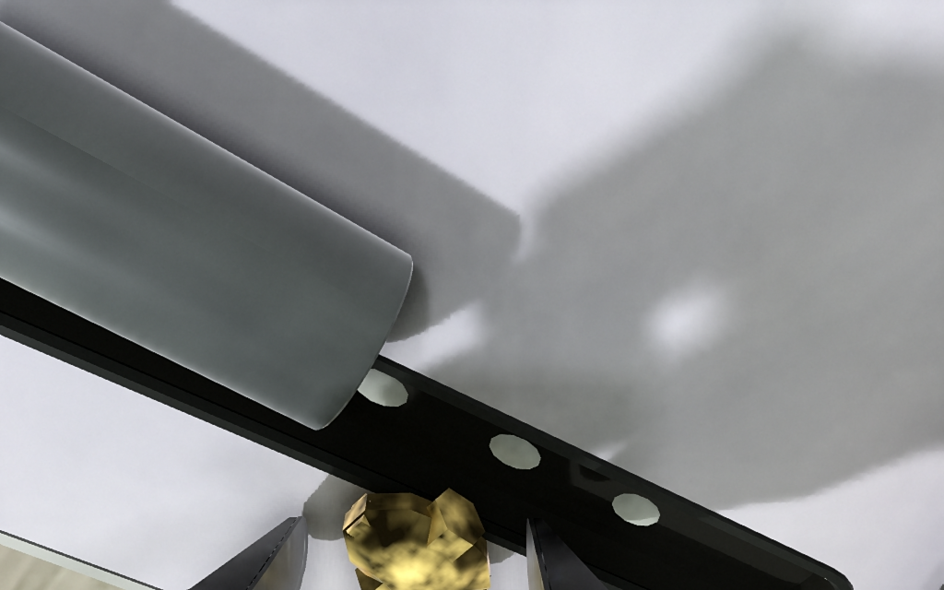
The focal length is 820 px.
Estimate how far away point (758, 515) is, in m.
0.120
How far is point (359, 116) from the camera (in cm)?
9.0
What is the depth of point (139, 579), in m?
0.127
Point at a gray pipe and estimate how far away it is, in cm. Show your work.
Position in the image: (195, 281)
Endpoints: (108, 329), (214, 143)
Size in pixels = √((214 - 108)² + (329 - 143)²) = 214 px
Real size ≈ 2.1 cm
Depth = focal length × real size / size in pixels = 820 × 2.1 / 214 = 8.0 cm
